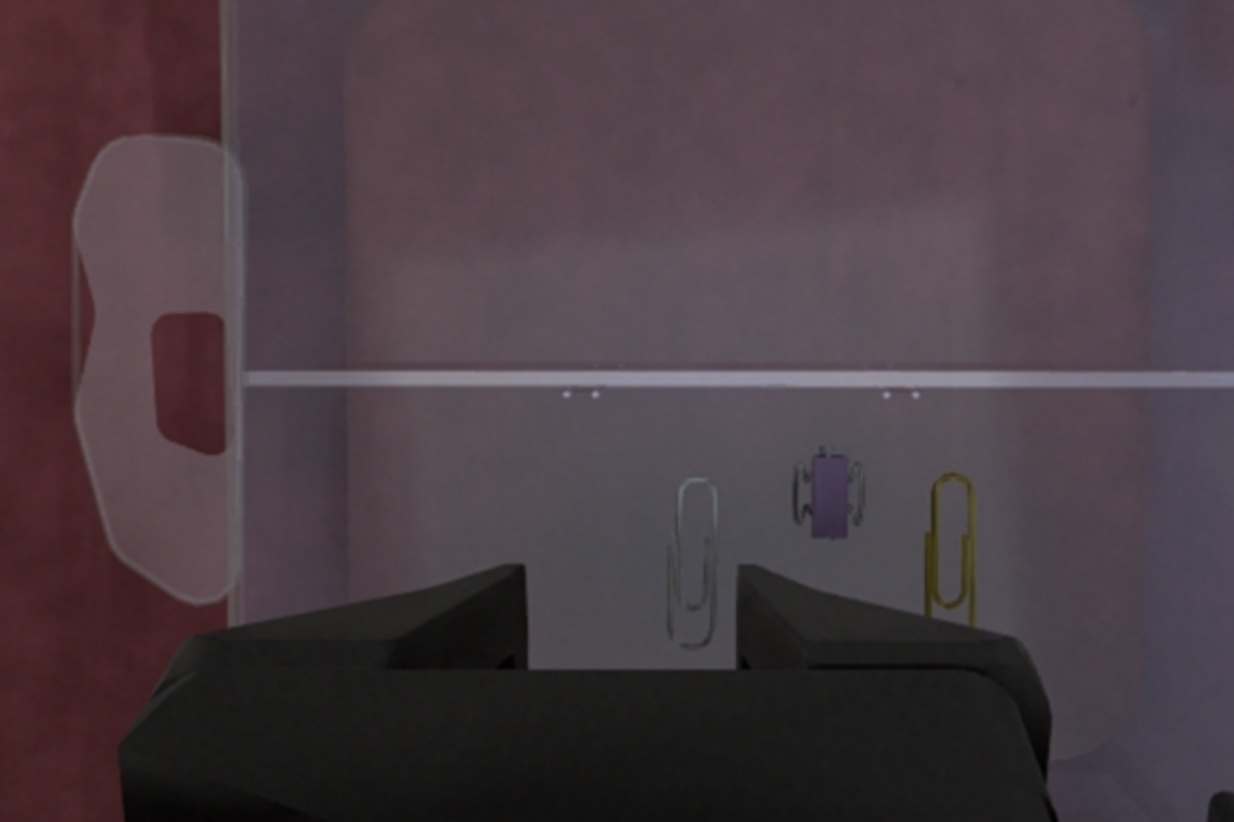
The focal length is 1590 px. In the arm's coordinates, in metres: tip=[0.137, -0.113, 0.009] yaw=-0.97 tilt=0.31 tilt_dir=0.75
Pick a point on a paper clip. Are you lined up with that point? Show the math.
Paper clip: pixel (677, 565)
Where the gripper would land: (659, 548)
Error right in the picture ≈ 0.003 m
Error up in the picture ≈ -0.002 m
Picture right, in the arm's axes = (cos(yaw), sin(yaw)) = (cos(-0.97), sin(-0.97)) = (0.565, -0.825)
Picture up, in the arm's axes = (-sin(yaw), cos(yaw)) = (0.825, 0.565)
Move = error right · picture right + error up · picture up = 0.003 · (0.565, -0.825) + (-0.002) · (0.825, 0.565) = (0.000, -0.004) m
Target = tip + move = (0.137, -0.113) + (0.000, -0.004) = (0.137, -0.117) m
Length of the move = √(0.000² + (-0.004)²) = 0.004 m
Lined up (within 0.02 m)? 0.004 < 0.02, so yes
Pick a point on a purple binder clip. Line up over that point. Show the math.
Purple binder clip: pixel (835, 524)
Where the gripper would land: (659, 548)
Error right in the picture ≈ 0.030 m
Error up in the picture ≈ 0.005 m
Picture right, in the arm's axes = (cos(yaw), sin(yaw)) = (cos(-0.97), sin(-0.97)) = (0.565, -0.825)
Picture up, in the arm's axes = (-sin(yaw), cos(yaw)) = (0.825, 0.565)
Move = error right · picture right + error up · picture up = 0.030 · (0.565, -0.825) + 0.005 · (0.825, 0.565) = (0.021, -0.022) m
Target = tip + move = (0.137, -0.113) + (0.021, -0.022) = (0.158, -0.135) m
Length of the move = √(0.021² + (-0.022)²) = 0.030 m
Already lined up (within 0.02 m)? 0.030 ≥ 0.02, so no
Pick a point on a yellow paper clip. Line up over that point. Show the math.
Yellow paper clip: pixel (934, 548)
Where the gripper would land: (659, 548)
Error right in the picture ≈ 0.047 m
Error up in the picture ≈ 0.001 m
Picture right, in the arm's axes = (cos(yaw), sin(yaw)) = (cos(-0.97), sin(-0.97)) = (0.565, -0.825)
Picture up, in the arm's axes = (-sin(yaw), cos(yaw)) = (0.825, 0.565)
Move = error right · picture right + error up · picture up = 0.047 · (0.565, -0.825) + 0.001 · (0.825, 0.565) = (0.027, -0.038) m
Target = tip + move = (0.137, -0.113) + (0.027, -0.038) = (0.164, -0.151) m
Length of the move = √(0.027² + (-0.038)²) = 0.047 m
Already lined up (within 0.02 m)? 0.047 ≥ 0.02, so no
